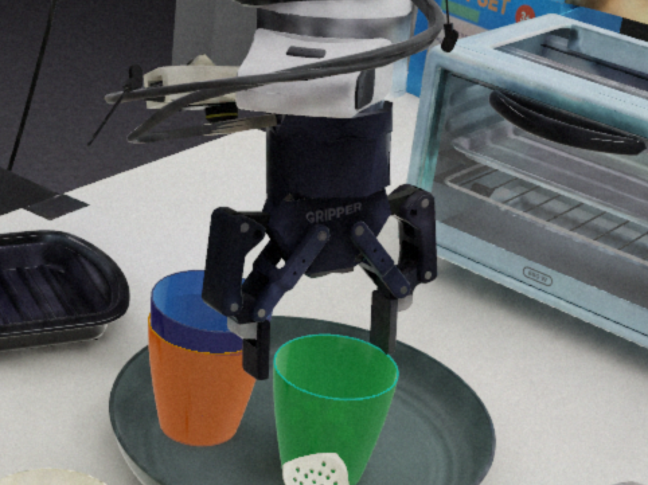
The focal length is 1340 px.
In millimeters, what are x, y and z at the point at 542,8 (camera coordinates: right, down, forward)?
(229, -245, 1412)

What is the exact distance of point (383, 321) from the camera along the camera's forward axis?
83.8 centimetres

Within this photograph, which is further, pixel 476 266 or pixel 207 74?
pixel 476 266

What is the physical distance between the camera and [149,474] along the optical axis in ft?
2.561

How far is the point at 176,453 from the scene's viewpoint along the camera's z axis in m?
0.852

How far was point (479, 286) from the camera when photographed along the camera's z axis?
114.0cm

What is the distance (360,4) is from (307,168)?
96 mm

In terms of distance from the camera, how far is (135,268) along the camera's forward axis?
3.589 ft

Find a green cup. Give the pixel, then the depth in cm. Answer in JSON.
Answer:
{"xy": [332, 406], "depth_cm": 78.9}

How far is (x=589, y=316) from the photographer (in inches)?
41.00

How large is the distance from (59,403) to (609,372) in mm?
419

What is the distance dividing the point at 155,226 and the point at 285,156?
1.407 feet

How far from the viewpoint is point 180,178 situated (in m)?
1.272

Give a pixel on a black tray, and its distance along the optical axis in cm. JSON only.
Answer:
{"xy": [31, 288], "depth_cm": 103.2}

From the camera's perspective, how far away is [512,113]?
0.992 meters

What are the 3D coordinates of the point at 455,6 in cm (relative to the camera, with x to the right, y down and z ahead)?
(14.6, -26.3, 149.9)

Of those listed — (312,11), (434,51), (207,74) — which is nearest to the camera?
(312,11)

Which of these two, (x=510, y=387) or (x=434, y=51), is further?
(x=434, y=51)

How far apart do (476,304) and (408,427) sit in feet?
0.731

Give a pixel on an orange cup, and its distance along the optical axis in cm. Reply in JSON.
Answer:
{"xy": [195, 402], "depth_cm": 83.8}
